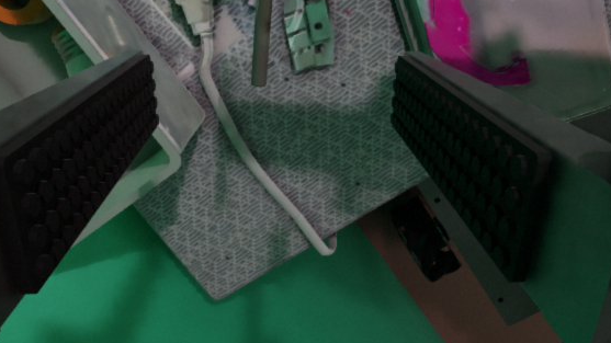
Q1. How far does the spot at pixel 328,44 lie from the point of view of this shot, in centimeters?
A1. 28.4 cm from the camera.

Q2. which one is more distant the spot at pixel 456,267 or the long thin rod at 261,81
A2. The spot at pixel 456,267, I'd say.

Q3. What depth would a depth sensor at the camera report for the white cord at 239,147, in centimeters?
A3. Somewhere near 30.7 cm.

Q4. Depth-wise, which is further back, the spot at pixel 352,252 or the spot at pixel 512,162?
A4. That's the spot at pixel 352,252.

